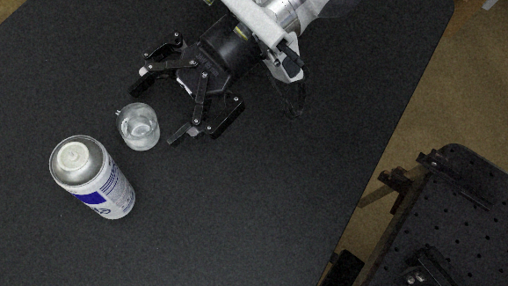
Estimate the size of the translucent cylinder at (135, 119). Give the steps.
Physical size ≈ 7.4 cm
Edge pixels: (128, 104), (150, 148)
Size in the image = √((150 - 128)² + (148 - 104)²) = 49 px
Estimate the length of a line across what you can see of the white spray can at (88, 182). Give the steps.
Physical size ≈ 5.6 cm
Edge pixels: (75, 196), (112, 159)
Size in the image = √((112 - 75)² + (196 - 159)²) = 52 px
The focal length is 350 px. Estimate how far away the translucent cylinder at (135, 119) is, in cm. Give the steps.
Depth = focal length × physical size / size in the image = 350 × 7.4 / 49 = 52.9 cm
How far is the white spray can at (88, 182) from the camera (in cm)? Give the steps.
Depth = focal length × physical size / size in the image = 350 × 5.6 / 52 = 37.7 cm
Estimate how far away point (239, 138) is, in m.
0.56
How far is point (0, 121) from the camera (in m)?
0.57
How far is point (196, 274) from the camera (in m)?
0.48
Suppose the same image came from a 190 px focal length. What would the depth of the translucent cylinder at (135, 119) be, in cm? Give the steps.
Depth = focal length × physical size / size in the image = 190 × 7.4 / 49 = 28.7 cm
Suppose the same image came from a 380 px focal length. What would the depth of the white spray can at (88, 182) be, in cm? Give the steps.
Depth = focal length × physical size / size in the image = 380 × 5.6 / 52 = 40.9 cm
